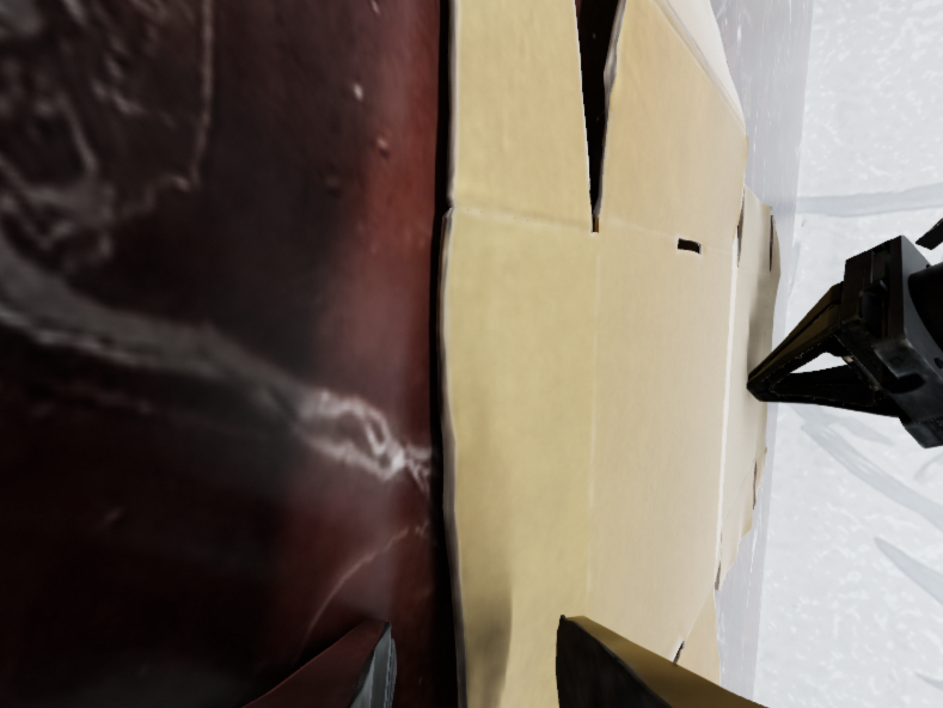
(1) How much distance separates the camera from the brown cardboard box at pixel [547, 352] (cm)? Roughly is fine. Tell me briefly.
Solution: Depth: 11 cm.
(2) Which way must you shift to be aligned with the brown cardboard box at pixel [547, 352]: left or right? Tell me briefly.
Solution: That's right.
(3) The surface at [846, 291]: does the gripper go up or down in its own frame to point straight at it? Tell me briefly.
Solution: It's up.
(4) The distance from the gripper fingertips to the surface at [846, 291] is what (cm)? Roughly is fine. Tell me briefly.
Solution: Estimated at 31 cm.
